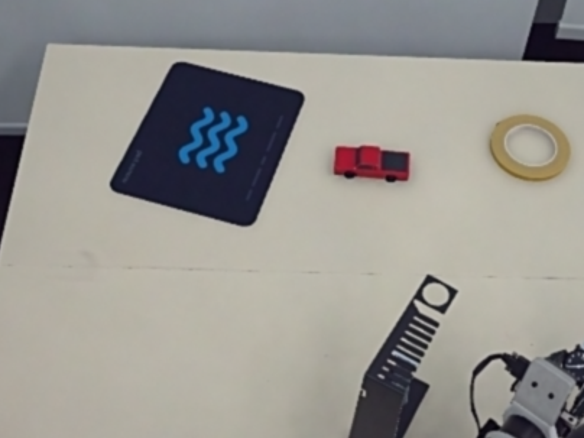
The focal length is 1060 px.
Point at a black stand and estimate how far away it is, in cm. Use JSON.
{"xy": [383, 412], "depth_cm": 115.4}
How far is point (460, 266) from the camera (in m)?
1.42
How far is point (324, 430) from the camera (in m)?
1.26
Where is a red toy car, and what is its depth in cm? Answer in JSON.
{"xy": [366, 165], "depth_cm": 148.4}
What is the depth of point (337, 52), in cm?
182.1
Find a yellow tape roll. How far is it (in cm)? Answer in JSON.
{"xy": [561, 148], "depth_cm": 155.4}
